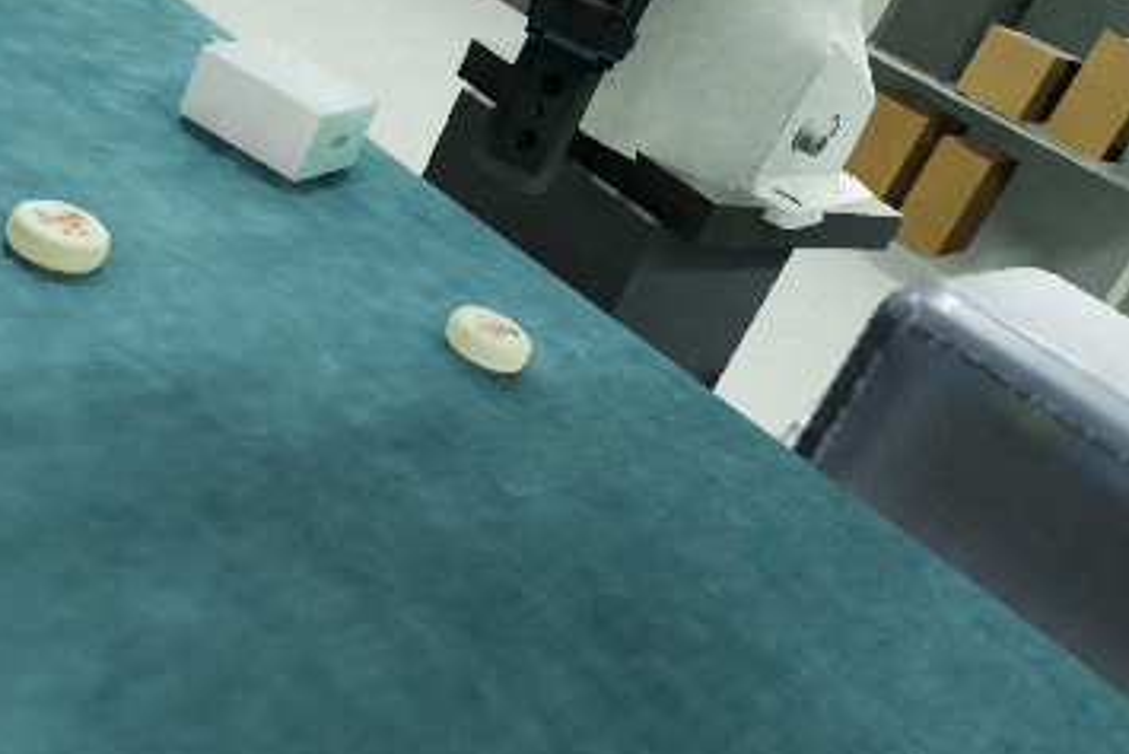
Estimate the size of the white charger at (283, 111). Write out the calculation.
Physical span ≈ 6.8 cm
Edge pixels: (197, 62), (356, 153)
Apparent span = √((356 − 197)² + (153 − 62)²) = 183 px
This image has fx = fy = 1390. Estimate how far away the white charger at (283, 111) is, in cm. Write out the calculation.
Distance from the camera = focal length × physical span / apparent span = 1390 × 6.8 / 183 = 51.7 cm
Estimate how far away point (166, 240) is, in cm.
40.6
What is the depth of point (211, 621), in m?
0.265
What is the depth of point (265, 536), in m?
0.297
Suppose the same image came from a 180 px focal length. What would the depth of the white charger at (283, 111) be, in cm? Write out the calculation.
Distance from the camera = focal length × physical span / apparent span = 180 × 6.8 / 183 = 6.7 cm
